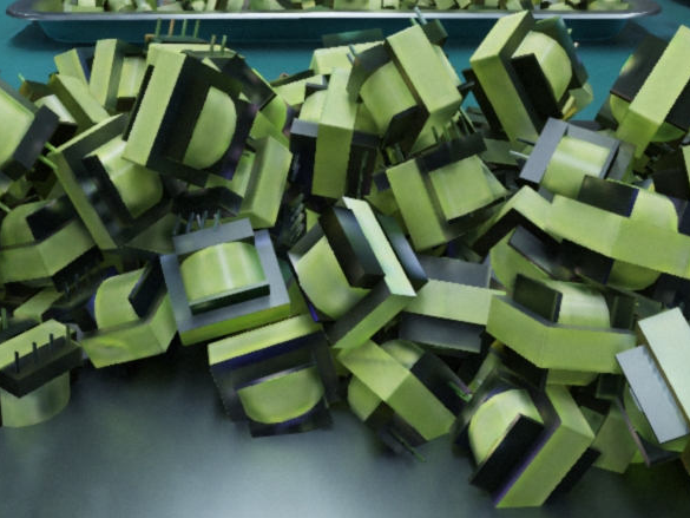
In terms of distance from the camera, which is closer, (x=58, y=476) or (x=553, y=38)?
(x=58, y=476)

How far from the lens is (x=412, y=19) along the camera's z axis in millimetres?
191

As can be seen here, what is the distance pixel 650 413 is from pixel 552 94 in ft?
0.245

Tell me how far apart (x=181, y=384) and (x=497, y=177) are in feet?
0.298

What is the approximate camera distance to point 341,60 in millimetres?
236

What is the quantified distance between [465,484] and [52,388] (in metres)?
0.086

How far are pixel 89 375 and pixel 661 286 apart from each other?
0.124 m

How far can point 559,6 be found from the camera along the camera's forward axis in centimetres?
51.7

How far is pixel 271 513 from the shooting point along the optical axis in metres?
0.163

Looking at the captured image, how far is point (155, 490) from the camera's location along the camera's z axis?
0.552 ft

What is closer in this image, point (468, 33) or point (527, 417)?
point (527, 417)

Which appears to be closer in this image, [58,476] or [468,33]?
[58,476]

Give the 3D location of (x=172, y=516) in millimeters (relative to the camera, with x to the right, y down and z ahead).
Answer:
(-31, 47, 162)

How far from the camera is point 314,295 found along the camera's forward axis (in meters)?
0.176

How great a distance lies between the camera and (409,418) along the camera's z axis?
7.03 inches

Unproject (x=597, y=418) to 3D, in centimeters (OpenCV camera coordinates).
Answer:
(4.9, 3.1, 17.8)

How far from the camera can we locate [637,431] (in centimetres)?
16.6
